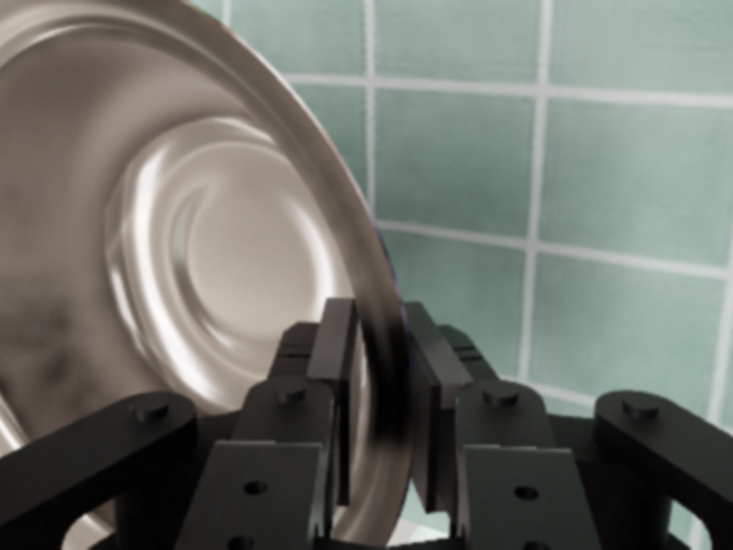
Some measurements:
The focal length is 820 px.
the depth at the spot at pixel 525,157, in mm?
203 mm
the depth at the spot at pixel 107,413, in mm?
109 mm
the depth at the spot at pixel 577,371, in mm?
210 mm
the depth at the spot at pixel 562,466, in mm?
89 mm
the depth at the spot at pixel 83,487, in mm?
94 mm
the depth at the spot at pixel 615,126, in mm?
189 mm
